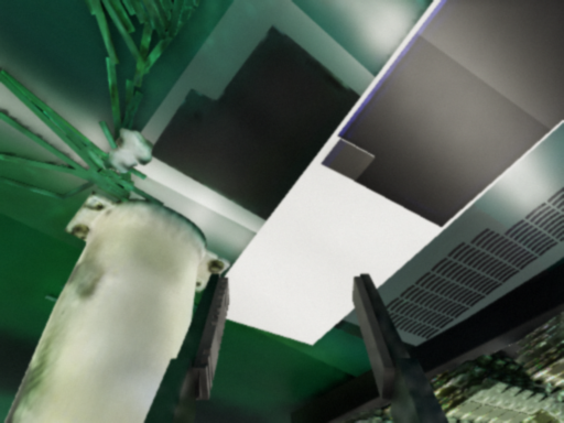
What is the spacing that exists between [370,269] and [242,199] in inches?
4.43

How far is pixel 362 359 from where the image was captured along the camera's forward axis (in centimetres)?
38.5

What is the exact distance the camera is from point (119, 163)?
8.89 inches

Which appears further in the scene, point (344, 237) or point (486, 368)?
point (486, 368)

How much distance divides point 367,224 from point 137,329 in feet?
0.502

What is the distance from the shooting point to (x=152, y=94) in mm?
206

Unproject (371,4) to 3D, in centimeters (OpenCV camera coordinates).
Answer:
(4.1, -9.4, 18.5)

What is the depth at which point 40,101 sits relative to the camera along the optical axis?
7.97 inches

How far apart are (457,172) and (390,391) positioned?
0.541 ft

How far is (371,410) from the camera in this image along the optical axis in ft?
1.282

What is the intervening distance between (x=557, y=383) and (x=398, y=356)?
0.281 meters

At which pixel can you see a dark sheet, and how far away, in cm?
(282, 60), 19.7 cm

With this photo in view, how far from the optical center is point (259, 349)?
381 mm

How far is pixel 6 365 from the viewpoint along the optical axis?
372mm

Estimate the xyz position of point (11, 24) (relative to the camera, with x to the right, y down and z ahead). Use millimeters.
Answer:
(-120, -83, 181)

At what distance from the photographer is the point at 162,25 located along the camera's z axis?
0.183m

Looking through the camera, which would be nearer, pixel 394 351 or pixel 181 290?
pixel 394 351

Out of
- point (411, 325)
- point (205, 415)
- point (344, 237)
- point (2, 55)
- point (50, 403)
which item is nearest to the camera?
point (50, 403)
